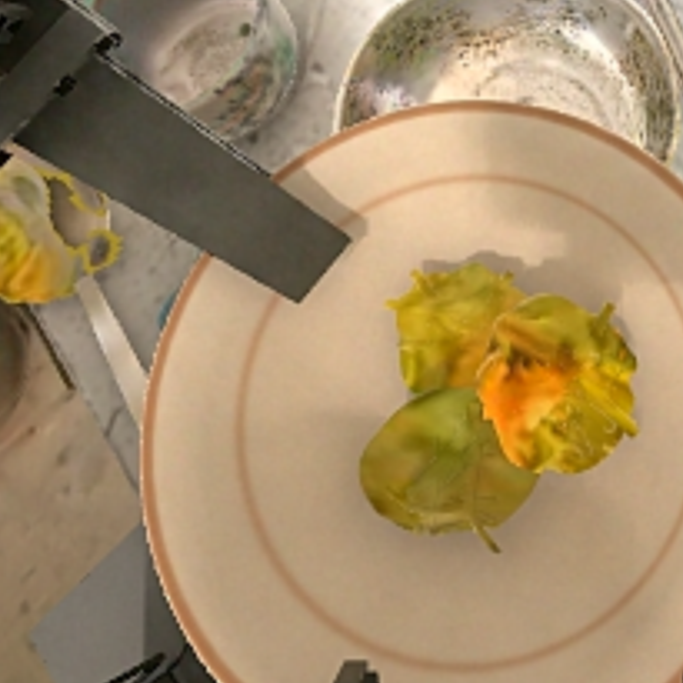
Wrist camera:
the spot at 318,564 distance from viewpoint: 17.8 cm
the spot at 624,408 depth (from camera): 15.3 cm
the spot at 178,464 depth estimate: 17.7 cm
